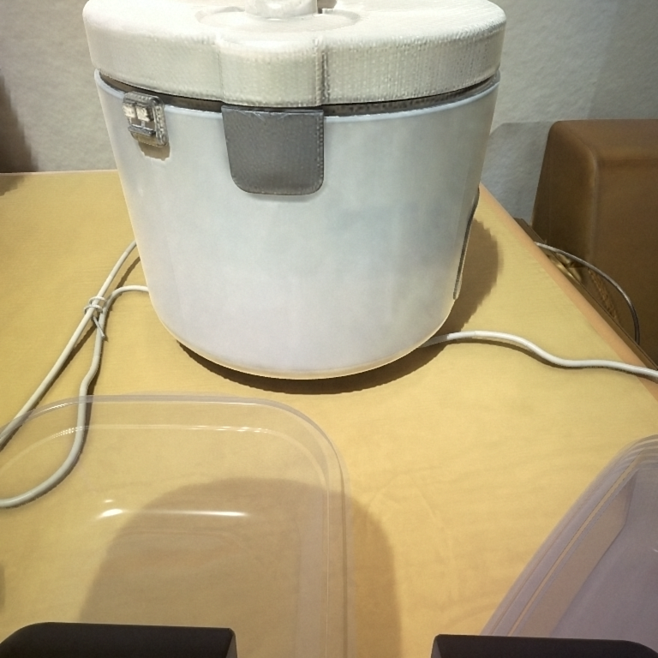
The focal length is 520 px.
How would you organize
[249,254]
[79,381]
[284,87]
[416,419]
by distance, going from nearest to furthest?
1. [284,87]
2. [249,254]
3. [416,419]
4. [79,381]

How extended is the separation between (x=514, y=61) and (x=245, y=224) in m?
0.62

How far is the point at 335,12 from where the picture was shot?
0.26 m

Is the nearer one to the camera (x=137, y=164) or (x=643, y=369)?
(x=137, y=164)

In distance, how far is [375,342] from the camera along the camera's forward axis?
0.35 meters

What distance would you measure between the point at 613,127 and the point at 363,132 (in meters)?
0.56

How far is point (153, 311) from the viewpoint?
0.46 meters

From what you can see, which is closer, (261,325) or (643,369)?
(261,325)

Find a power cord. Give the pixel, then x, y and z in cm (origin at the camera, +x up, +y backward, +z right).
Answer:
(93, 370), at (-3.2, -39.4, -17.9)

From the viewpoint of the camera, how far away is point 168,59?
0.814ft

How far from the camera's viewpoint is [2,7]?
2.007ft

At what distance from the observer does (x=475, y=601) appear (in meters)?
0.27

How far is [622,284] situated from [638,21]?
15.05 inches

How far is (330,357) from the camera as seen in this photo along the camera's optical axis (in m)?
0.35

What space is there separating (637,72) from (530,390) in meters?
0.64

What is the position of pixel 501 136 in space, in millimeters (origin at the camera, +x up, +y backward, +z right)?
(296, -796, 266)

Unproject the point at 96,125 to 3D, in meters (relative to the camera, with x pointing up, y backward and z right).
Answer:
(0.278, -0.706, -0.318)

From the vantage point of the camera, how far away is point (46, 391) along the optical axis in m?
0.39
